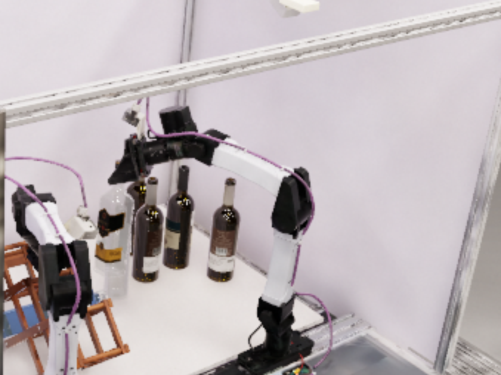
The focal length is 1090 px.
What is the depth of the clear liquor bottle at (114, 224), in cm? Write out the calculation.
Physical size ≈ 22.6 cm
Edge pixels: (109, 277), (118, 183)
Size in pixels = √((118 − 109)² + (277 − 183)²) = 94 px
Distance = focal length × physical size ÷ size in pixels = 1090 × 22.6 ÷ 94 = 262.1 cm
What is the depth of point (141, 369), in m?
2.530
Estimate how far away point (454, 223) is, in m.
2.506
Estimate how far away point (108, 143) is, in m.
3.069
